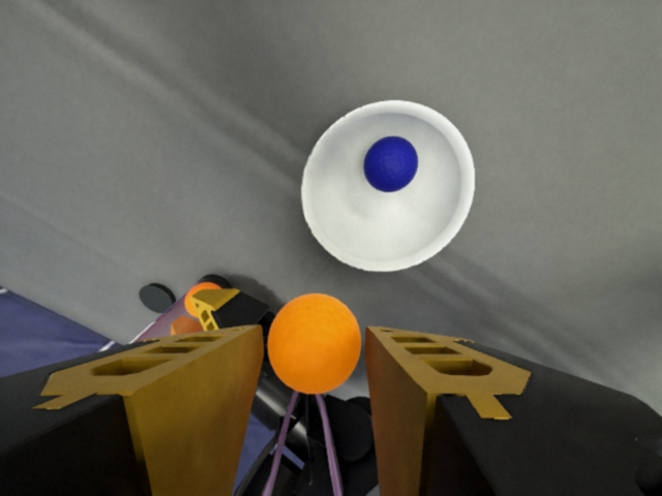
Where's the blue golf ball at pixel (386, 163) relative to you, gripper frame, all three ways? I need it in cm. Number only. Count right and down and forward as positive. [4.3, -8.2, 7.5]
Need the left-right offset of the black round tube cap at pixel (157, 299) wrt the fingertips. I need it in cm. Number only. Use signs: + is right. -20.3
Question for the scene: gripper goes 40 centimeters ahead in its facing direction — is the black round tube cap at pixel (157, 299) still beyond it? Write 1 for yes and 0 for no. 0
